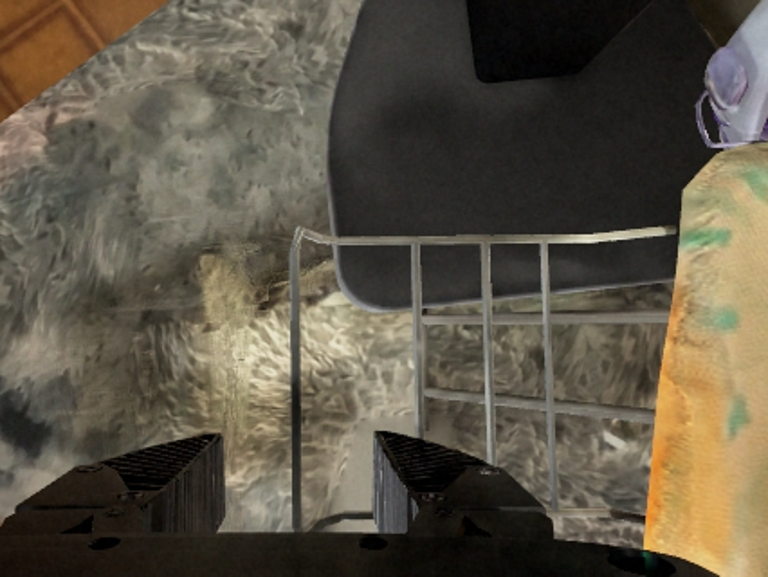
**Question:** To have my jaws aim straight at the ironing board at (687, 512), which way in my camera view: up or down?
**Answer:** In image space, the end effector points at the ironing board after moving down.

**Question:** left/right + up/down from the tool axis to the surface at (759, 65)
Answer in centimetres. No need to be exact.
**Answer:** Getting the TCP in line with the surface at (759, 65) takes 20 centimeters to the right and 16 centimeters up.

**Question:** Relative to my gripper, is the ironing board on the left or the right?
**Answer:** To line up with the ironing board, the gripper must shift right.

**Question:** How far away along the pointing direction is the ironing board from the gripper fingertips? Answer in centimetres. No need to be exact.
**Answer:** In the gripper's forward direction, the gap from the tips to the ironing board measures 3 centimeters.

**Question:** In order to align with the surface at (740, 105), should the arm translate left or right?
**Answer:** Measured against the claw, the surface at (740, 105) lies right.

**Question:** Is the surface at (731, 426) positioned to the left or right of the gripper in this frame?
**Answer:** Compared with the jaws, the surface at (731, 426) is off to the right.

**Question:** Robot, how far up or down in your own frame do you need to shift to line up with the surface at (740, 105)? Answer in centimetres. No need to be exact.
**Answer:** From the hand camera's perspective, the surface at (740, 105) is offset from the gripper centerline by 15 centimeters up.

